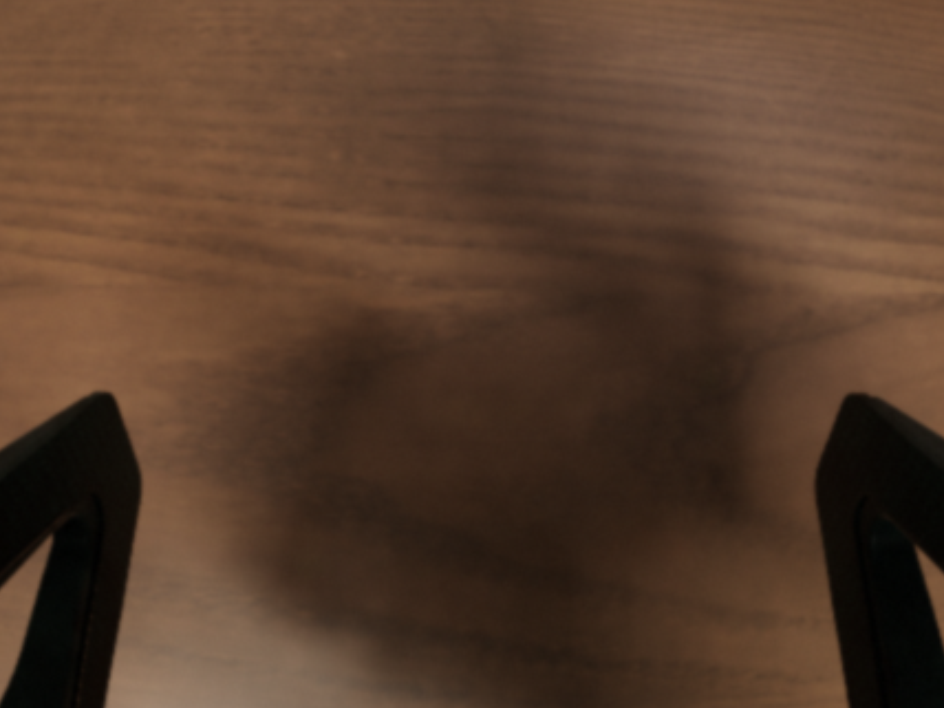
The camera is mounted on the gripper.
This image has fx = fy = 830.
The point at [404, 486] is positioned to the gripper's left.
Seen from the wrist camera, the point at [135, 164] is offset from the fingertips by 0.090 m left.
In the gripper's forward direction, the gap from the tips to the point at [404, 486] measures 0.054 m.
